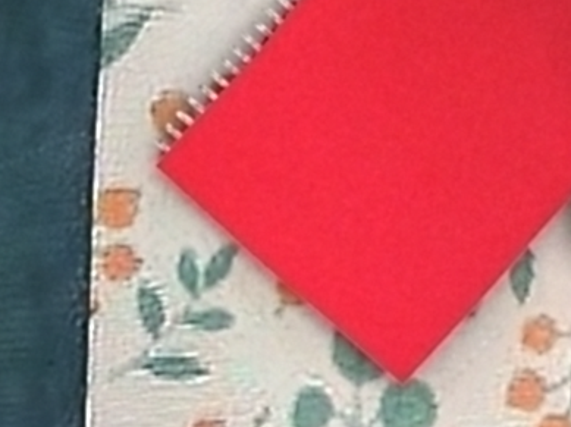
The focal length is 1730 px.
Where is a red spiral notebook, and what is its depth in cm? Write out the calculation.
Location: (513, 81)
Opposite edges: (294, 1), (549, 221)
Apparent size = √((549 − 294)² + (221 − 1)²) = 337 px
Real size ≈ 16.6 cm
Distance from the camera = focal length × real size ÷ apparent size = 1730 × 16.6 ÷ 337 = 85.2 cm
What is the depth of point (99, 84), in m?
0.87
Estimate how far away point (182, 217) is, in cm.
87.1
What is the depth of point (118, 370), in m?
0.87
